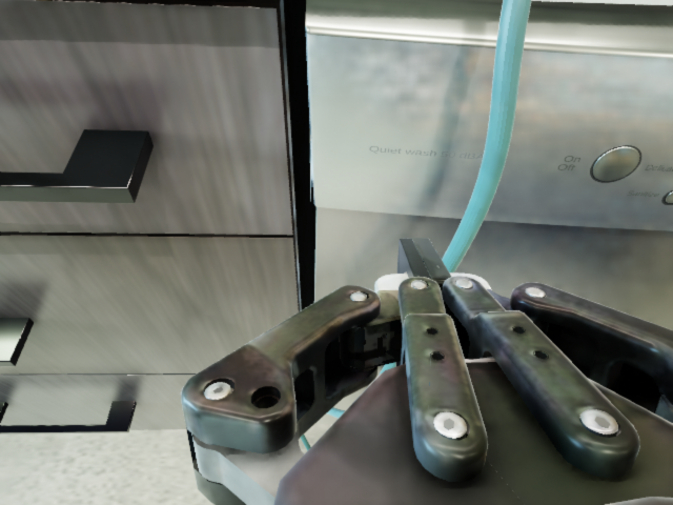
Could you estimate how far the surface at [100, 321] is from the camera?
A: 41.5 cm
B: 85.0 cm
A
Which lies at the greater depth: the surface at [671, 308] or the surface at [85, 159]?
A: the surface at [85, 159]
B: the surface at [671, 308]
B
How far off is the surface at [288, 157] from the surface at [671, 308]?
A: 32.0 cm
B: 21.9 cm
A
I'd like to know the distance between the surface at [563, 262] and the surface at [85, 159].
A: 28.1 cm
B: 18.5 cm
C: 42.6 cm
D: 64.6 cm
A
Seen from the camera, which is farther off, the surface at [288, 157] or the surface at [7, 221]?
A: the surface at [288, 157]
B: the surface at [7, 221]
B
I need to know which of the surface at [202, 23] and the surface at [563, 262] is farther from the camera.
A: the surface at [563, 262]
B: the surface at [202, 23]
A
